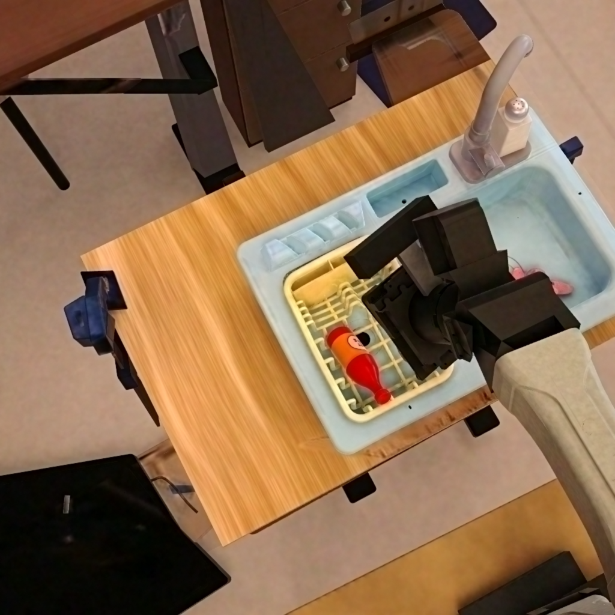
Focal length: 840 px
The camera sees the grey faucet spout at <477, 126> at a depth of 35.6 in.
The vector from the red bottle at <367, 368> to the point at <510, 53> has a length of 13.9 in.
The point at <486, 210> is at a depth of 40.1 in.
